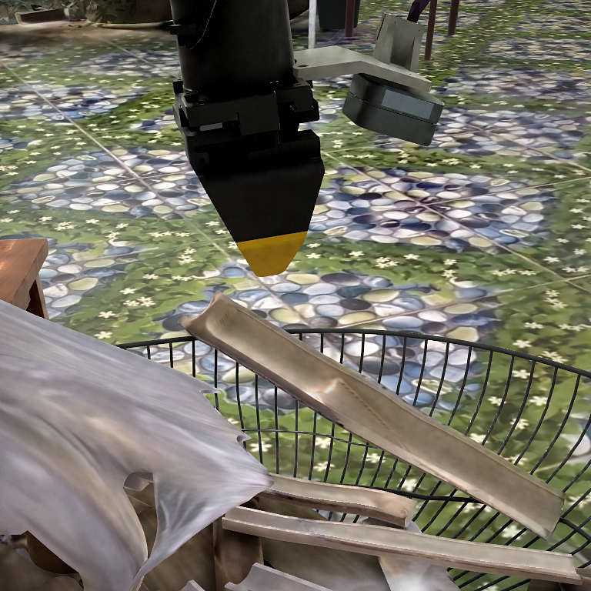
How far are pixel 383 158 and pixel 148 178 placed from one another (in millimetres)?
492

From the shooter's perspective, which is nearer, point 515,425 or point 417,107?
point 417,107

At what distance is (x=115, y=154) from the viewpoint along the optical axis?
89.00 inches

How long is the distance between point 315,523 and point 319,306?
0.982m

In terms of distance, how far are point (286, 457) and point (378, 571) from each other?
2.019ft

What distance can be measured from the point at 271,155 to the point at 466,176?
161.4cm

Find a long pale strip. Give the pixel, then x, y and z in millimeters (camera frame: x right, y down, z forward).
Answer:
(441, 549), at (68, 119, 495)

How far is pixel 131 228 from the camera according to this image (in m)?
1.809

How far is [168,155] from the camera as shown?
2.249 metres

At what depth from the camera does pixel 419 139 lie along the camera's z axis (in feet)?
1.736

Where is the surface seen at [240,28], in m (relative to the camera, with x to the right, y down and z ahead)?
(-0.026, -0.125, 0.494)

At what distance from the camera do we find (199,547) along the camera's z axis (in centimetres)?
51.4

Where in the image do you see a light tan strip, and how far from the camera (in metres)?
(395,504), 0.523 metres

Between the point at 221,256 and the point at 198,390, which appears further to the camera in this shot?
the point at 221,256

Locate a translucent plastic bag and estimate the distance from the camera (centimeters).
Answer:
[154,415], 45.8 centimeters

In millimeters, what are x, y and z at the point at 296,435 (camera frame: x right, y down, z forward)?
(1, 81, 610)

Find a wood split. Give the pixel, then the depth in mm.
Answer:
(475, 477), 550 mm

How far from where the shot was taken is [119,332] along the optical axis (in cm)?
141.4

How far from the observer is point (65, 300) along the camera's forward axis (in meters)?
1.517

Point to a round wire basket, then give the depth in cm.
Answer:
(468, 344), 60.8 cm

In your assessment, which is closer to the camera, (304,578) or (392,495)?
(304,578)

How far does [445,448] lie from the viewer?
0.562 meters
